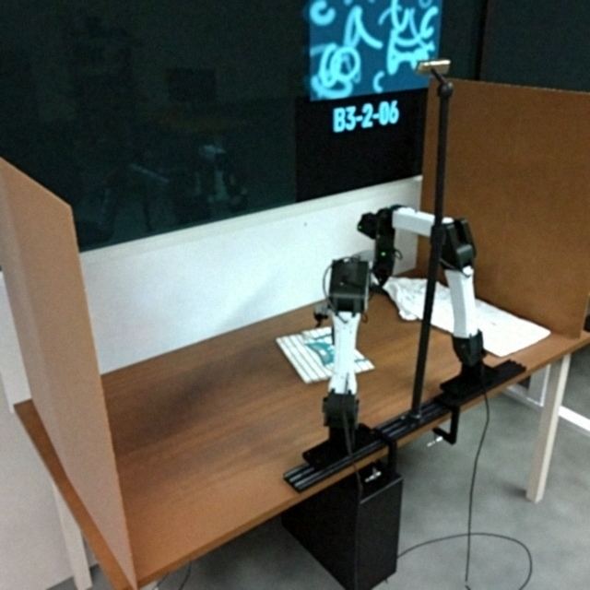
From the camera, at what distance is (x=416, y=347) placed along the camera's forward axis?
2.063m

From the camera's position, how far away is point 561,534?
7.447 feet

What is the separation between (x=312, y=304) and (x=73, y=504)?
3.913 feet

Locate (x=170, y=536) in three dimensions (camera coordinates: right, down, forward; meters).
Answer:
(-0.270, 0.522, 1.339)

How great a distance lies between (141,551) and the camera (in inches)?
51.23

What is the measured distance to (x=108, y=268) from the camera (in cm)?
183.4

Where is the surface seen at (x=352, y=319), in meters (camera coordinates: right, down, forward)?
(0.137, 0.058, 1.471)

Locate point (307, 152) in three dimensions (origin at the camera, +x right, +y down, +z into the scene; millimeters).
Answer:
(44, -503, 2183)

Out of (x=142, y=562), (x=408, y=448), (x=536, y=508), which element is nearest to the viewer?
(x=142, y=562)

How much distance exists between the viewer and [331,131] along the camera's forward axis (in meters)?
2.215

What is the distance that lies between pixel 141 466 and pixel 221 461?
199mm

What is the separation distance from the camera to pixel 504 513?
7.771ft

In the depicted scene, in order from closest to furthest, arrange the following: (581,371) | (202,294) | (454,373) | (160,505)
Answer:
(160,505), (454,373), (202,294), (581,371)

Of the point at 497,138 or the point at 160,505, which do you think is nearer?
the point at 160,505

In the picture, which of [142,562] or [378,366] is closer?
[142,562]

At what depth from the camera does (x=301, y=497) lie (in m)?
1.461

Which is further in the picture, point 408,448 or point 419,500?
point 408,448

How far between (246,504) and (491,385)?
0.825 m

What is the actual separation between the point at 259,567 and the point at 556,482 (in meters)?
1.254

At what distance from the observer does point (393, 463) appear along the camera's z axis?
1.583 metres

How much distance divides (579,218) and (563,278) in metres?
0.215

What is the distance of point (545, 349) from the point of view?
6.671 ft

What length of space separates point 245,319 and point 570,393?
1.826m
